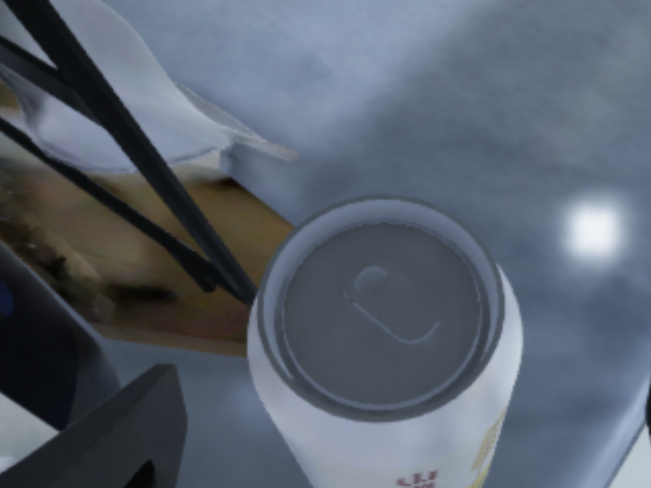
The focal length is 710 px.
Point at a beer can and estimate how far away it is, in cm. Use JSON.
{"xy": [425, 328], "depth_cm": 15.7}
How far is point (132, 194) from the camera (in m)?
0.30
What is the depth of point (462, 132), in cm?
33.2
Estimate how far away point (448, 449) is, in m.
0.15
